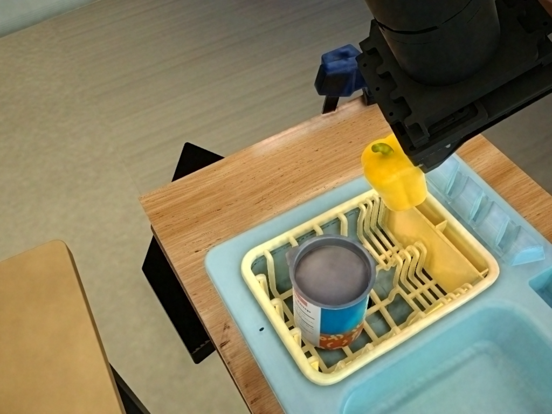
So how far away from us is the yellow dish rack seen at [426, 225] in this picture? Answer in a sentence. -> It's about 0.471 m away.
So how far away from us is the point at [382, 30] in this picture? Answer in a sentence. -> It's about 0.271 m away.
So how far away from us is the point at [523, 386] in this picture? Answer in a sentence. -> It's about 0.436 m away.
